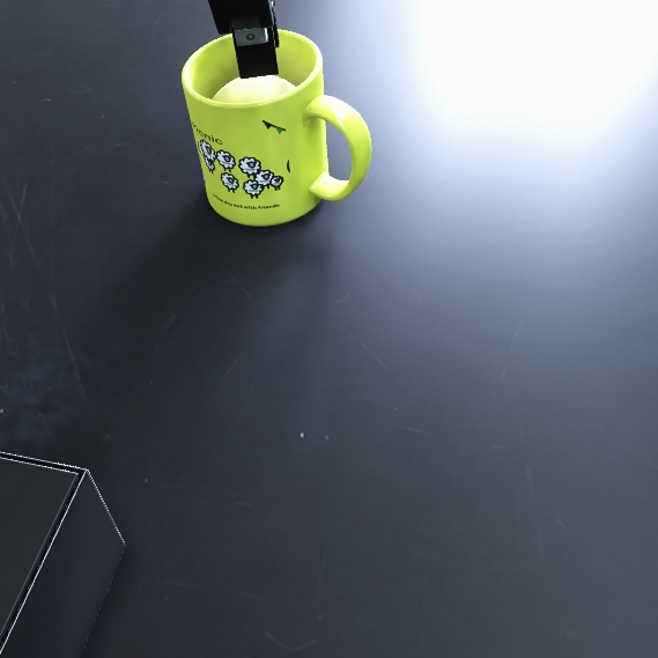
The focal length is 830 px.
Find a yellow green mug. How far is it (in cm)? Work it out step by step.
Pixel: (256, 147)
Edges: (196, 142), (351, 107)
Span in pixels = sqrt((351 - 196)^2 + (142 - 107)^2) = 159 px
Physical span: about 9.9 cm
Depth = focal length * physical span / span in pixels = 830 * 9.9 / 159 = 51.7 cm
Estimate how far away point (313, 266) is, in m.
0.52
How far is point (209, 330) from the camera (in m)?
0.50
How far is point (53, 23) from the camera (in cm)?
78.9
